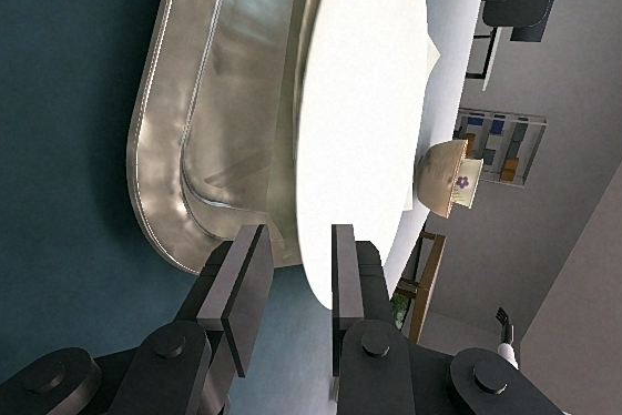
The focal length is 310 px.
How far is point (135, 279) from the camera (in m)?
0.09
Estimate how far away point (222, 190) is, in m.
0.11
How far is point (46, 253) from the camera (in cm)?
6.7
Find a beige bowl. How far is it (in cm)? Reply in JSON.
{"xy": [440, 190], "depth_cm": 42.8}
